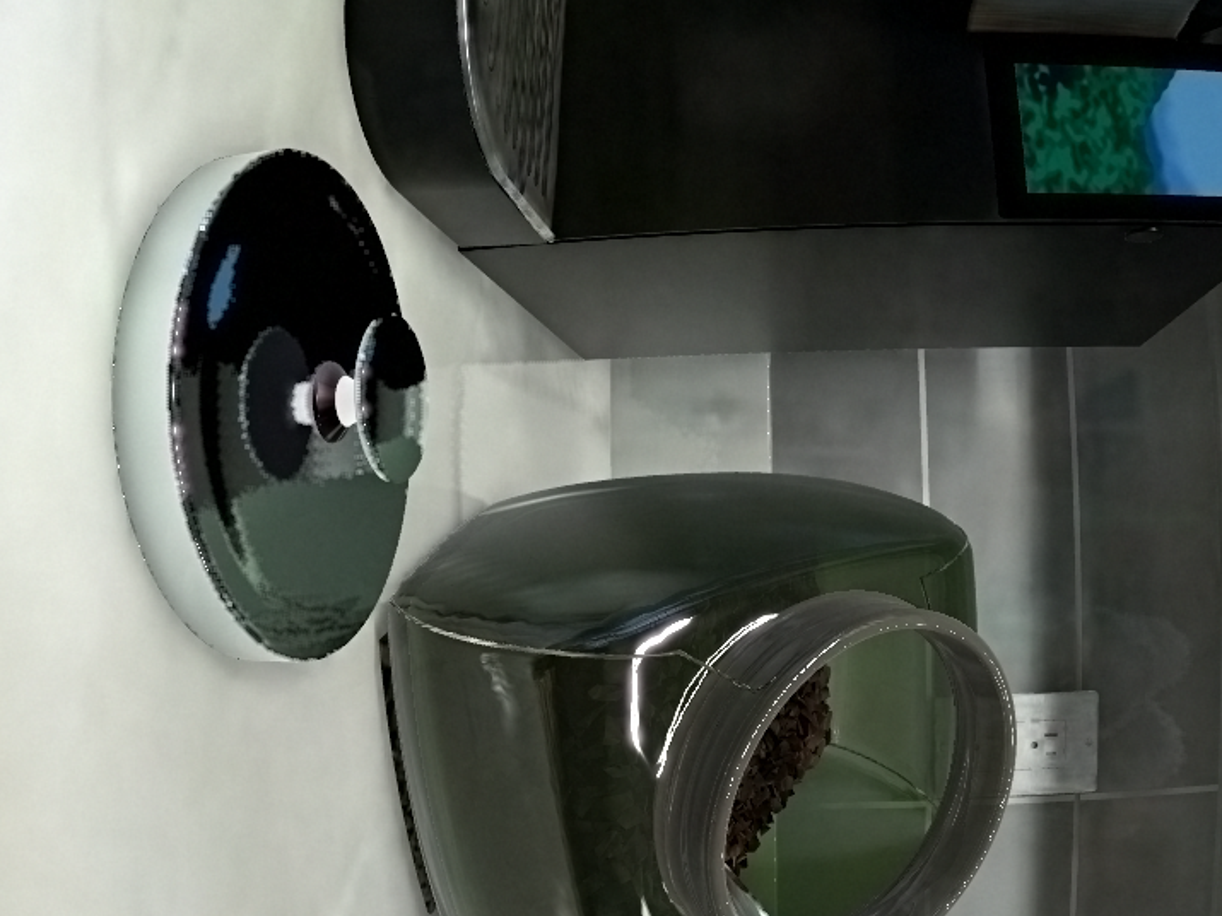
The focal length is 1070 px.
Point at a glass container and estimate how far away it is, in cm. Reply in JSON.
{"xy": [530, 665], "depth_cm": 28.0}
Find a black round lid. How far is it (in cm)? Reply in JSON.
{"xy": [240, 443], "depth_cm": 20.9}
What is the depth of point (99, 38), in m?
0.17
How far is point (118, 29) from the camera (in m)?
0.18
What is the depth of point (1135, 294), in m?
0.48
